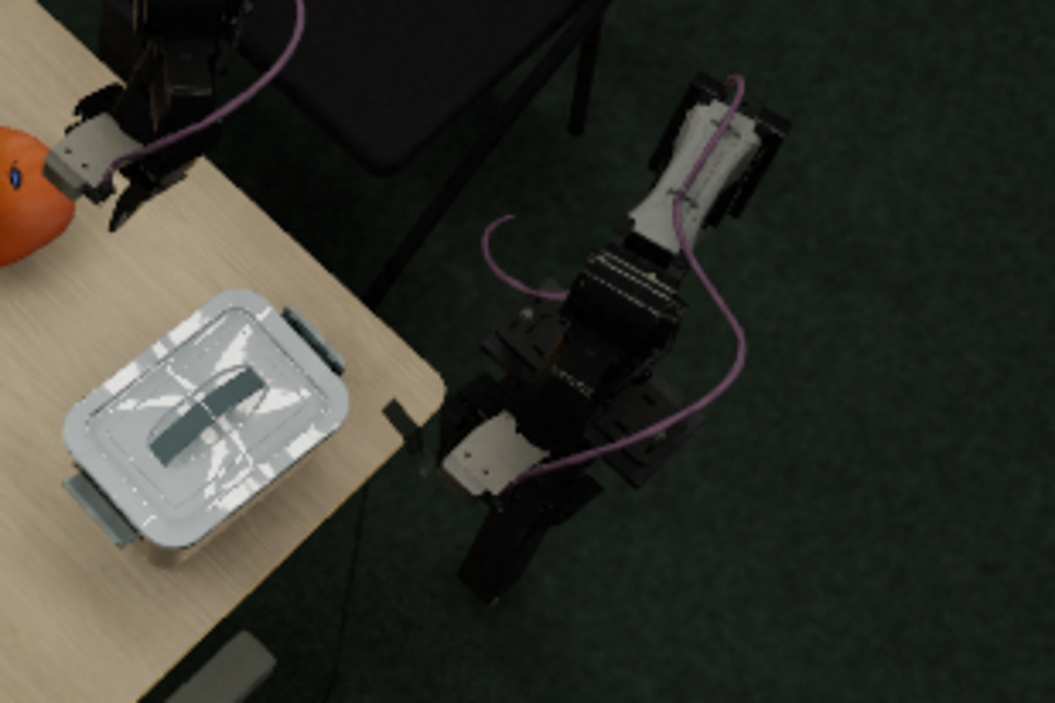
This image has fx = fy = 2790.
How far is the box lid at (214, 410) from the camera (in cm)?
266.7
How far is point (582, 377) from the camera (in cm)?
216.1
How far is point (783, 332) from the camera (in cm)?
343.5
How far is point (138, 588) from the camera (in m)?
2.64
